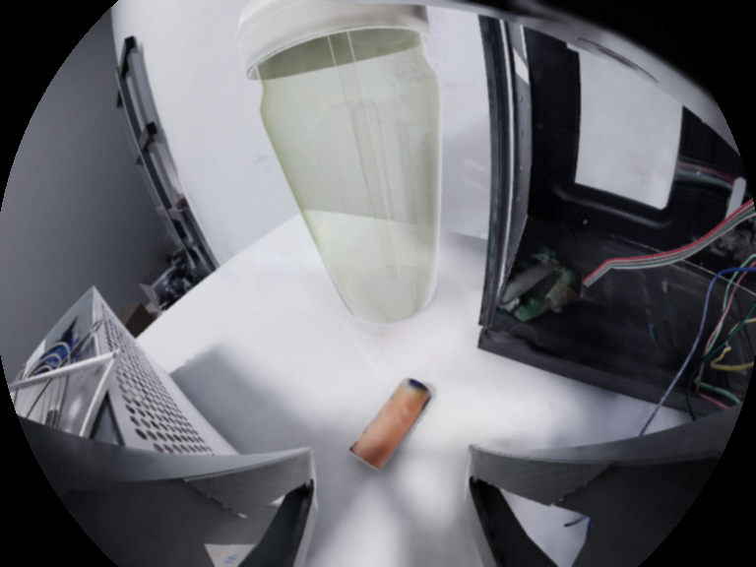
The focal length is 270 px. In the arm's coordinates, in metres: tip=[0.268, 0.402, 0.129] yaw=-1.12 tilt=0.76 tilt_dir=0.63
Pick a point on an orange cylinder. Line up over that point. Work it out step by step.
Orange cylinder: pixel (389, 432)
Going straight down, the gripper lands at: (400, 481)
Offset right in the image ≈ -0.003 m
Offset up in the image ≈ 0.021 m
Image right, in the arm's axes = (cos(yaw), sin(yaw)) = (cos(-1.12), sin(-1.12)) = (0.436, -0.900)
Image up, in the arm's axes = (-sin(yaw), cos(yaw)) = (0.900, 0.436)
Move = offset right · image right + offset up · image up = -0.003 · (0.436, -0.900) + 0.021 · (0.900, 0.436) = (0.018, 0.012) m
Target = tip + move = (0.268, 0.402) + (0.018, 0.012) = (0.286, 0.414) m
Distance to move = √(0.018² + 0.012²) = 0.022 m
Lined up to begin with (within 0.02 m)? 0.022 ≥ 0.02, so no
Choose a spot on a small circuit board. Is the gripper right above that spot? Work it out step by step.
Small circuit board: pixel (534, 302)
Going straight down, the gripper lands at: (400, 481)
Offset right in the image ≈ 0.091 m
Offset up in the image ≈ 0.088 m
Image right, in the arm's axes = (cos(yaw), sin(yaw)) = (cos(-1.12), sin(-1.12)) = (0.436, -0.900)
Image up, in the arm's axes = (-sin(yaw), cos(yaw)) = (0.900, 0.436)
Move = offset right · image right + offset up · image up = 0.091 · (0.436, -0.900) + 0.088 · (0.900, 0.436) = (0.119, -0.044) m
Target = tip + move = (0.268, 0.402) + (0.119, -0.044) = (0.387, 0.358) m
Distance to move = √(0.119² + (-0.044)²) = 0.127 m
Lined up (within 0.02 m)? 0.127 ≥ 0.02, so no
